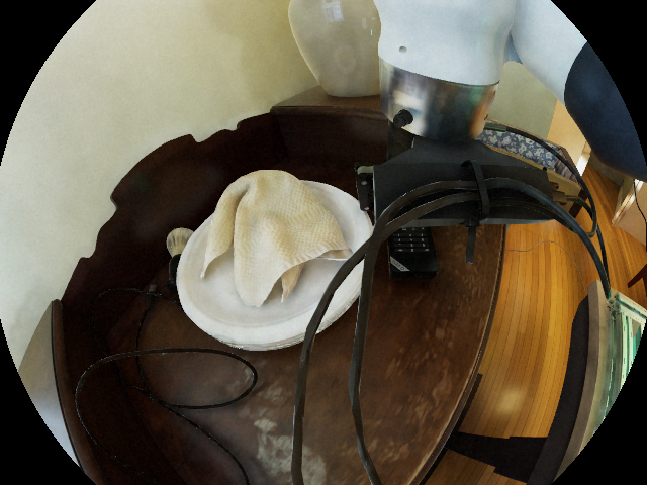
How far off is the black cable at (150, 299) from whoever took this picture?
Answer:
The black cable at (150, 299) sits about 28 centimetres away.
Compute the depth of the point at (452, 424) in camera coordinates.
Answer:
The point at (452, 424) sits about 14 centimetres away.
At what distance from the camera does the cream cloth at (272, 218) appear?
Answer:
I'd say 27 centimetres.
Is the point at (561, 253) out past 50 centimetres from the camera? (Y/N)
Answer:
Y
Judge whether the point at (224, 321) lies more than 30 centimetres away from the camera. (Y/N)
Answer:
N
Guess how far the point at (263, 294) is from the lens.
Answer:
About 22 centimetres.
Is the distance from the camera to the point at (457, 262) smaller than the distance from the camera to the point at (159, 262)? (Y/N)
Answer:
Y
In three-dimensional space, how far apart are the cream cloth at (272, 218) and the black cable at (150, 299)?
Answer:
Close to 24 centimetres.
